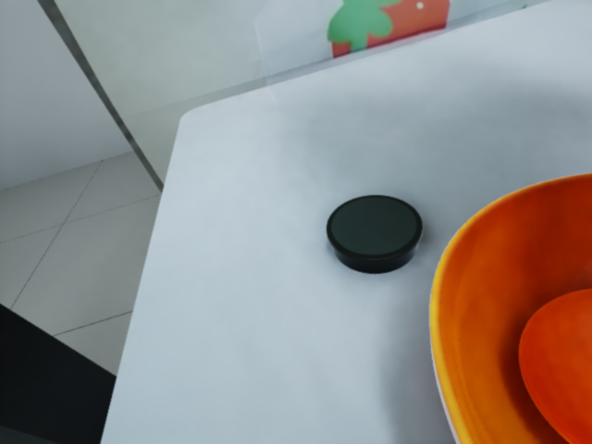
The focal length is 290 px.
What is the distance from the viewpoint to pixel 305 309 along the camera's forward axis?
134 millimetres

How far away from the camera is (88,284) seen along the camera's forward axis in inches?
49.97

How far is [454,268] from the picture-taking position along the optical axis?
80 millimetres

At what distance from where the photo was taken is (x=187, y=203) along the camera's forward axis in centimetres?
22.1

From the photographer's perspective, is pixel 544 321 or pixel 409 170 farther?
pixel 409 170

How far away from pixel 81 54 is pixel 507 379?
1.660 ft

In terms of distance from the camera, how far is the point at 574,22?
326mm

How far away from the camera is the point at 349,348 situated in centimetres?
11.7

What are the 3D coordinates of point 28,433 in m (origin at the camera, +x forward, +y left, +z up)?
(0.338, 0.308, -0.243)

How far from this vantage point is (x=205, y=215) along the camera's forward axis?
0.670 feet

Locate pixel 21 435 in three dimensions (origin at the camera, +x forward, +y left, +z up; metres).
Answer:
(0.336, 0.314, -0.244)

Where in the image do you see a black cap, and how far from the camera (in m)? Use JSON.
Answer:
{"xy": [368, 218], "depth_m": 0.150}

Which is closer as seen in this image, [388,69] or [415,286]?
[415,286]

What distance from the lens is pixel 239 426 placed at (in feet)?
0.343

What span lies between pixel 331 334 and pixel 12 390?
42.6cm

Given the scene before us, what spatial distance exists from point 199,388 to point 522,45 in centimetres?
42.0

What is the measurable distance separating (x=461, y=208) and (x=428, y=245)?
0.109 feet

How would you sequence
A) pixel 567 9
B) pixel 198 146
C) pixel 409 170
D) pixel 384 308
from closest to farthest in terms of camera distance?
1. pixel 384 308
2. pixel 409 170
3. pixel 198 146
4. pixel 567 9
